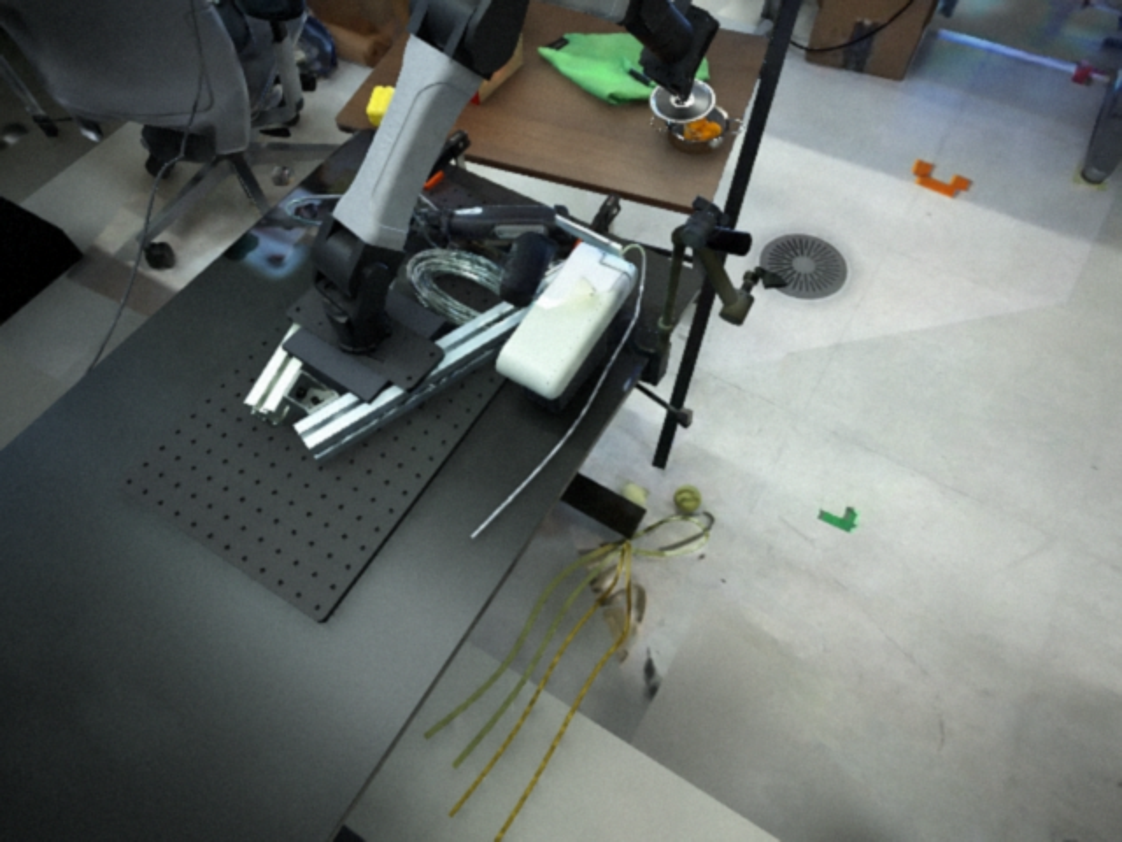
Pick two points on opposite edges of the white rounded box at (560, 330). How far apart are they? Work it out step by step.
True size ~ 20.5 cm
Endpoints: (531, 398), (601, 235)
Size in the image = sqrt((601 - 531)**2 + (398 - 235)**2) = 177 px
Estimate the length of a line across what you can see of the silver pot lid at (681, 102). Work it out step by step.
True size ~ 9.8 cm
Endpoints: (650, 108), (715, 97)
Size in the image = sqrt((715 - 650)**2 + (108 - 97)**2) = 66 px
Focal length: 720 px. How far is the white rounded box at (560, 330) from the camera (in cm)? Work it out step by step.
Depth = focal length * true size / size in the image = 720 * 20.5 / 177 = 83.4 cm
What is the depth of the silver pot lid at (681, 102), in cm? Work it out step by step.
Depth = focal length * true size / size in the image = 720 * 9.8 / 66 = 106.9 cm
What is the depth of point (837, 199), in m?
2.054
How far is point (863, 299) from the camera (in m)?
1.874
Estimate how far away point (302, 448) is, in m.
0.841
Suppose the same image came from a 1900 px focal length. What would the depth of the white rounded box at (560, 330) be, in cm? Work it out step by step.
Depth = focal length * true size / size in the image = 1900 * 20.5 / 177 = 220.1 cm
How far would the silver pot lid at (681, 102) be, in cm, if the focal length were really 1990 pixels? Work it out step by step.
Depth = focal length * true size / size in the image = 1990 * 9.8 / 66 = 295.5 cm
